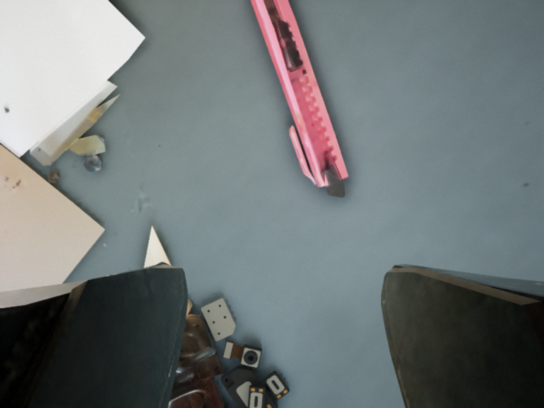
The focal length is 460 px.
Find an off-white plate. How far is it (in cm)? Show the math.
Pixel: (226, 326)
Opposite edges: (211, 302), (227, 336)
Span in pixels = √((227 − 211)² + (336 − 302)²) = 38 px
Physical span ≈ 1.8 cm
Depth = focal length × physical span ÷ span in pixels = 460 × 1.8 ÷ 38 = 21.8 cm
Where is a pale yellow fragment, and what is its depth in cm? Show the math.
Pixel: (93, 142)
Opposite edges: (68, 148), (104, 143)
Span in pixels = √((104 − 68)² + (148 − 143)²) = 36 px
Physical span ≈ 1.8 cm
Depth = focal length × physical span ÷ span in pixels = 460 × 1.8 ÷ 36 = 23.0 cm
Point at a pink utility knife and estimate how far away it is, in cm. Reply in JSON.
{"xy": [309, 107], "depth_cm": 22.3}
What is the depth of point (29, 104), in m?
0.227
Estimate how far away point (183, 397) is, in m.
0.216
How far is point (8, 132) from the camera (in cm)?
22.7
